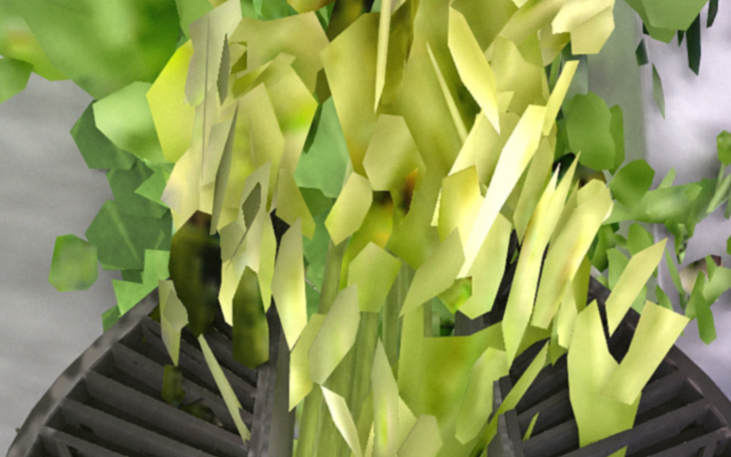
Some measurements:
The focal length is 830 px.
Prompt: I want to know how far the surface at (475, 442) is from the camera.
1. 88 mm
2. 350 mm
3. 176 mm
Response: 1

Prompt: Let me check the distance from the surface at (475, 442) to the surface at (209, 130).
1. 43 mm
2. 89 mm
Response: 1

Prompt: How far off is the surface at (124, 204) from whoever took this picture?
1. 441 mm
2. 231 mm
Response: 2

